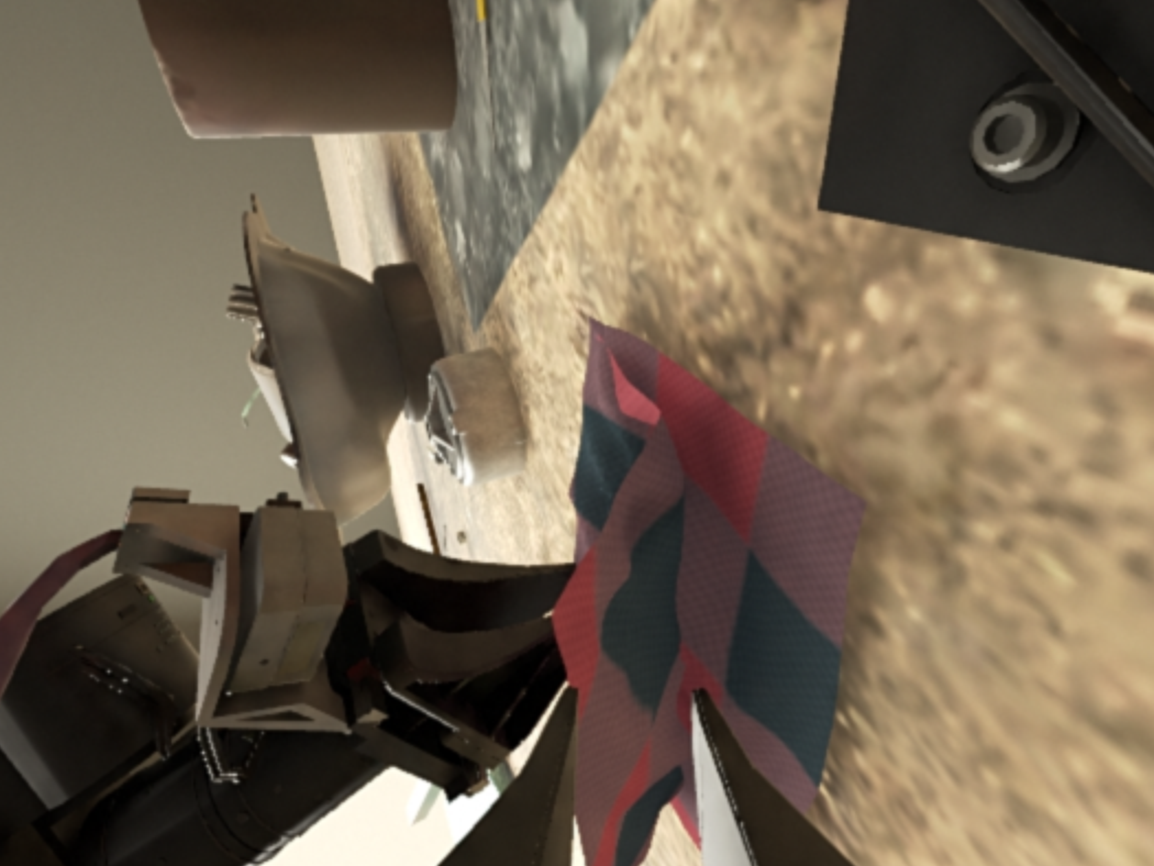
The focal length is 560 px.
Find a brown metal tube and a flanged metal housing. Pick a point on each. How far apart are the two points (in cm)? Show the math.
Brown metal tube: at (262, 31), depth ≈ 30.4 cm
Flanged metal housing: at (350, 370), depth ≈ 55.7 cm
Difference in the image plane ≈ 19.9 cm
Depth difference = 55.7 - 30.4 = 25.3 cm
Straight-line distance = √(difference in the image plane² + depth difference²) = √(19.9² + 25.3²) = 32.2 cm
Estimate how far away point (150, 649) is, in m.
0.213
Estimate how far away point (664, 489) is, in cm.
18.5
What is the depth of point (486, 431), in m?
0.389
